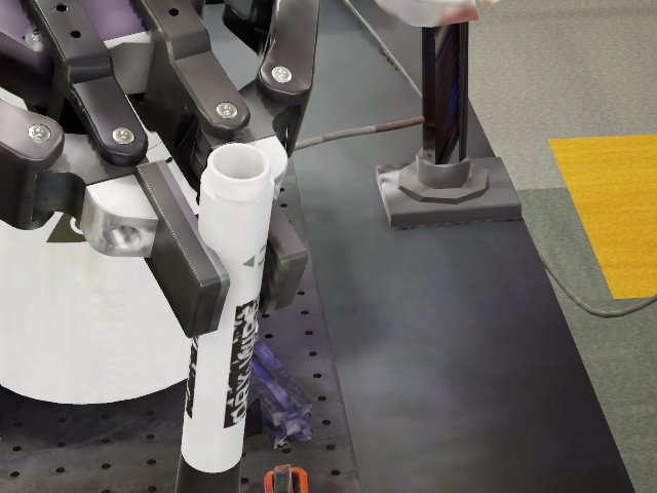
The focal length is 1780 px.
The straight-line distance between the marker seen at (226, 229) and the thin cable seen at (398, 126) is 33.3 in.
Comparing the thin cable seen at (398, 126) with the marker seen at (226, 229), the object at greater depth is the thin cable.
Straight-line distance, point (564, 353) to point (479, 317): 2.7 in.
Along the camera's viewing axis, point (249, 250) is 15.9 in out.
